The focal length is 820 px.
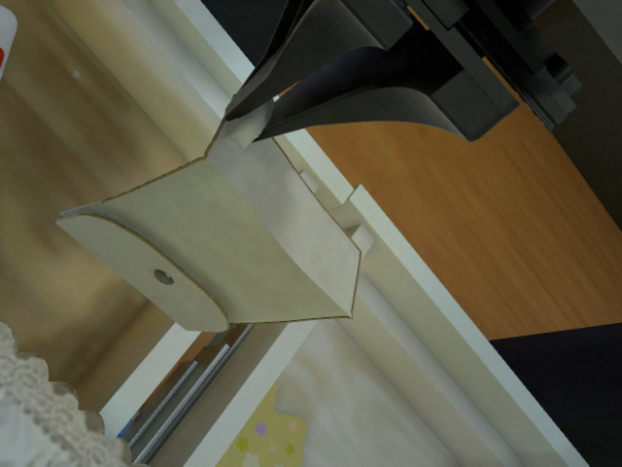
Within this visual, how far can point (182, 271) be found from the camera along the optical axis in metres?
0.368

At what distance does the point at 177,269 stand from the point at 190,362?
0.233m

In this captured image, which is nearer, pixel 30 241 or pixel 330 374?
pixel 30 241

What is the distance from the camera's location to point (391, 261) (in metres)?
0.642

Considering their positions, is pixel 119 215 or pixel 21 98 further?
pixel 21 98

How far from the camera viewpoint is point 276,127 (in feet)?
0.993

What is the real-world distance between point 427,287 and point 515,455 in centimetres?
20.3

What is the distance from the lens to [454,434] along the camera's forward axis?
73.5cm

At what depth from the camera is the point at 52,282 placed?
0.562 meters

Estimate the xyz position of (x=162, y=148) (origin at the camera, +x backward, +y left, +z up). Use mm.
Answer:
(-636, 115, 66)

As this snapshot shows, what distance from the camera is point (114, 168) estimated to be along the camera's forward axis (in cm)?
60.7

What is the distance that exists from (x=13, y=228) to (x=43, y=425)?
0.188 meters

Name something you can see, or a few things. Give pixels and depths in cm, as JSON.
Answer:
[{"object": "beige pouch", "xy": [282, 253], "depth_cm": 32.1}]

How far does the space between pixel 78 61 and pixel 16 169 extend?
0.099 meters

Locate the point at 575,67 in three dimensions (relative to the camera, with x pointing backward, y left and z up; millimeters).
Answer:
(-1872, -605, 379)

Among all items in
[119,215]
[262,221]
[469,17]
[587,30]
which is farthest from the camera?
[587,30]

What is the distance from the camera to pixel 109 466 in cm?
42.5

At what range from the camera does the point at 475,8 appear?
0.219 meters
